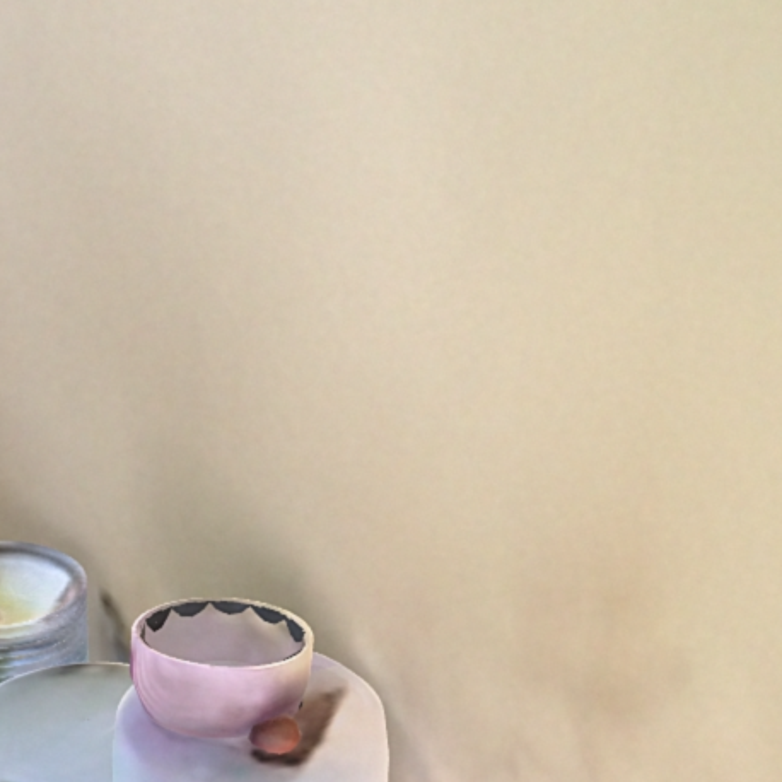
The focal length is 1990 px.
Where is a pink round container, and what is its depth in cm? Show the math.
Pixel: (175, 694)
Endpoints: (130, 655), (307, 683)
Apparent span = sqrt((307 - 130)**2 + (683 - 655)**2) = 179 px
Physical span ~ 9.3 cm
Depth = focal length * physical span / apparent span = 1990 * 9.3 / 179 = 103.4 cm
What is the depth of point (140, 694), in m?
1.04
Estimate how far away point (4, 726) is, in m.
1.22
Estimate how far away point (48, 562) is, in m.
1.38
